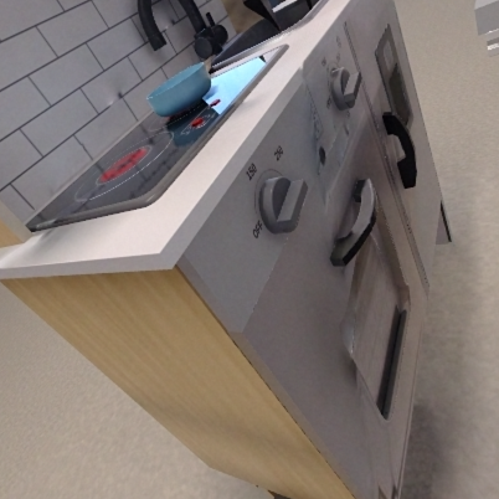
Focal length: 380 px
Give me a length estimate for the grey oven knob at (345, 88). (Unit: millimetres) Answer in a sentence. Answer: The estimate for the length of the grey oven knob at (345, 88) is 40 mm.
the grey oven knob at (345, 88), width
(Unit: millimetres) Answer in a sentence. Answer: The physical width of the grey oven knob at (345, 88) comes out to 27 mm.
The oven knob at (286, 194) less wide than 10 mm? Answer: No
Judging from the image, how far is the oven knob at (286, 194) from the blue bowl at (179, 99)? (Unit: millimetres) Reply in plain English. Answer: Straight-line distance, the oven knob at (286, 194) to the blue bowl at (179, 99): 178 mm.
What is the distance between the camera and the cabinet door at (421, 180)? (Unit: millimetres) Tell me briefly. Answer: The depth of the cabinet door at (421, 180) is 647 mm.
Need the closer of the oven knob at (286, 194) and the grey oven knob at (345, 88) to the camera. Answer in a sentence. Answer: Between the oven knob at (286, 194) and the grey oven knob at (345, 88), the lens is nearest to the oven knob.
